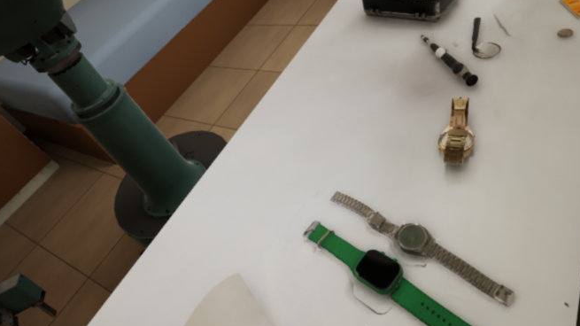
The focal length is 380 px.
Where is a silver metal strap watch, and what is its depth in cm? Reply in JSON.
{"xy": [415, 236], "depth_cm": 42.9}
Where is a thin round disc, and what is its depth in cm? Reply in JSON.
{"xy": [485, 51], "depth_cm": 60.2}
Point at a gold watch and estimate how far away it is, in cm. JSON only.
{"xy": [453, 136], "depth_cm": 46.4}
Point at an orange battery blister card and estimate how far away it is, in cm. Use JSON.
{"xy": [576, 4], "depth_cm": 60.6}
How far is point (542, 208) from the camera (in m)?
0.417
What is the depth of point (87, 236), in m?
1.747
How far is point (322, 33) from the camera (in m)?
0.793
